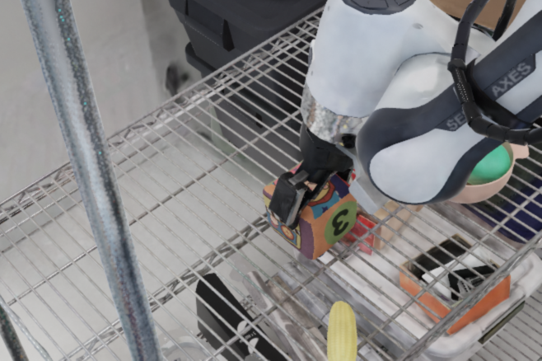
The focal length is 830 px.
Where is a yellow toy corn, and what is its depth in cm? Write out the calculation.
Position in the image: (338, 324)
Edge pixels: (327, 330), (356, 330)
Span in pixels = 356 − 327 = 29 px
Actual span ≈ 3.1 cm
Depth = focal length × actual span ÷ span in pixels = 830 × 3.1 ÷ 29 = 88.7 cm
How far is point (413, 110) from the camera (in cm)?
67.1
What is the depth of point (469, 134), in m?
0.65
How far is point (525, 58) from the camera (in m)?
0.58
